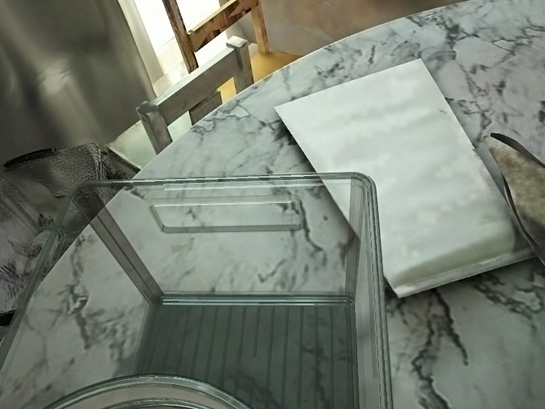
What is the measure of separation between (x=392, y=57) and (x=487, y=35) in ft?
0.329

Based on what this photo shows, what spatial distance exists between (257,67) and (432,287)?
3.768 ft

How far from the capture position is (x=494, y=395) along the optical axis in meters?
0.265

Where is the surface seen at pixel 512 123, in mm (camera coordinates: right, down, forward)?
(205, -69, 392)

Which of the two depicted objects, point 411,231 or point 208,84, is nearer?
point 411,231

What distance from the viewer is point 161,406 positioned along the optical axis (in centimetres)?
15.4

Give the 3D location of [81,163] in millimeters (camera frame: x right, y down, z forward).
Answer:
(-486, -104, 1170)

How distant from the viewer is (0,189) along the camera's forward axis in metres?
1.155

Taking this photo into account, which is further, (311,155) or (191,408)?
(311,155)

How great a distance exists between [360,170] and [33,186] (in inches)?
42.18

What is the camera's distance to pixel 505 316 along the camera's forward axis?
0.959 feet

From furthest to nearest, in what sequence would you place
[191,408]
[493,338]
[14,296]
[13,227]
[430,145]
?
[13,227] → [14,296] → [430,145] → [493,338] → [191,408]

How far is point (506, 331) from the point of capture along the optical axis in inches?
11.28

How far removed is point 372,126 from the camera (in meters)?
0.395

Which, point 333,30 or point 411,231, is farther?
point 333,30

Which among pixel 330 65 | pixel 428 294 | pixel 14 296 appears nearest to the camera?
pixel 428 294

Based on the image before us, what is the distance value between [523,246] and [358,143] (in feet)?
0.474

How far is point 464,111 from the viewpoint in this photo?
0.408 metres

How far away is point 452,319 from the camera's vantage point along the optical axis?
29.5 cm

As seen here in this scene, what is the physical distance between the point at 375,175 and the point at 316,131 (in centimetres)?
7.1

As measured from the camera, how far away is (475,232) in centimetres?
31.7

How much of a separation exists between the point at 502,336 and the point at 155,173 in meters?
0.295

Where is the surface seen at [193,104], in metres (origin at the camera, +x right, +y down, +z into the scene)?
(-0.152, -0.193, 0.882)
